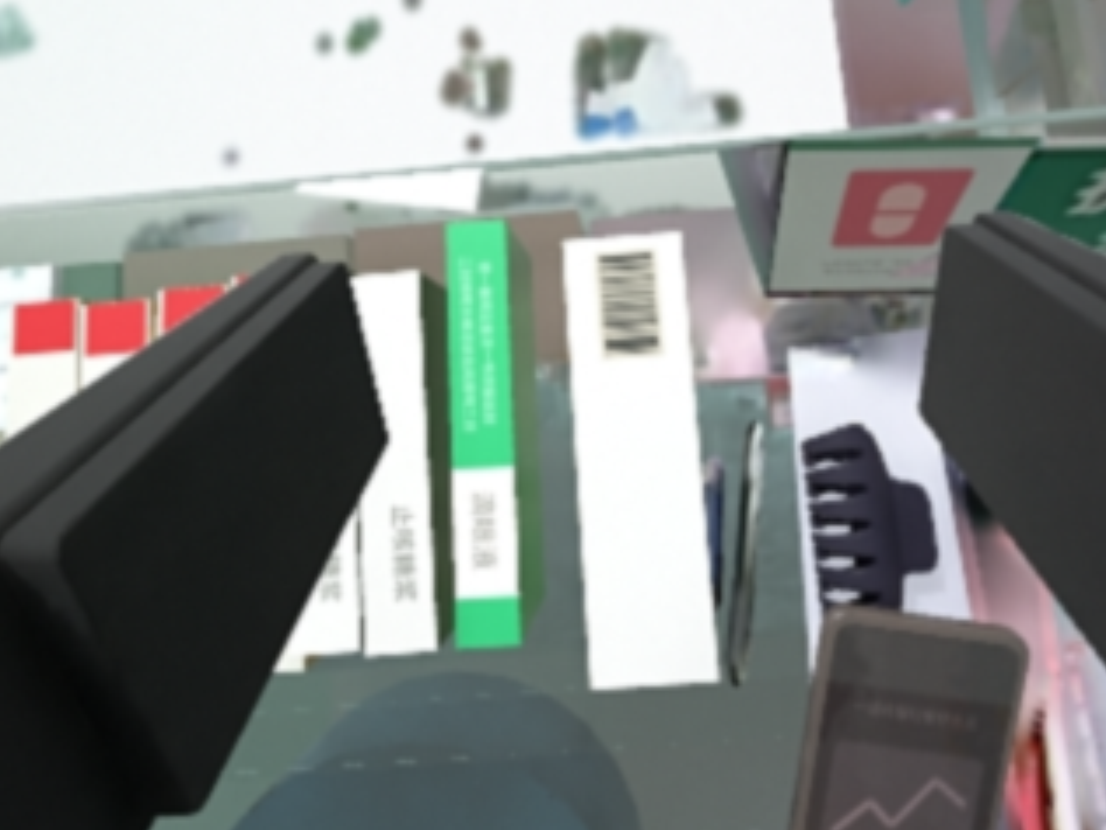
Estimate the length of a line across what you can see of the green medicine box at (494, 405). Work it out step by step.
Real size ≈ 14.8 cm
Endpoints: (490, 220), (501, 647)
Size in the image = sqrt((501 - 490)^2 + (647 - 220)^2) = 427 px
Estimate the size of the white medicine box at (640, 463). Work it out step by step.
Real size ≈ 13.2 cm
Endpoints: (626, 234), (654, 685)
Size in the image = sqrt((654 - 626)^2 + (685 - 234)^2) = 452 px
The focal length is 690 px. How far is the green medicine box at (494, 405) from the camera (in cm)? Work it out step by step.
Depth = focal length * real size / size in the image = 690 * 14.8 / 427 = 23.9 cm
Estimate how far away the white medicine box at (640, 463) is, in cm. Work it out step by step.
Depth = focal length * real size / size in the image = 690 * 13.2 / 452 = 20.2 cm
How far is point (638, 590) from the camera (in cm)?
19.9
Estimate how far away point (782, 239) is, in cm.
26.7
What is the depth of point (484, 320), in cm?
24.6
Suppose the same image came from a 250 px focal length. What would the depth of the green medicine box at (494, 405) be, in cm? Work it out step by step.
Depth = focal length * real size / size in the image = 250 * 14.8 / 427 = 8.7 cm
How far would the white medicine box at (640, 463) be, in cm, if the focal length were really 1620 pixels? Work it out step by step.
Depth = focal length * real size / size in the image = 1620 * 13.2 / 452 = 47.3 cm
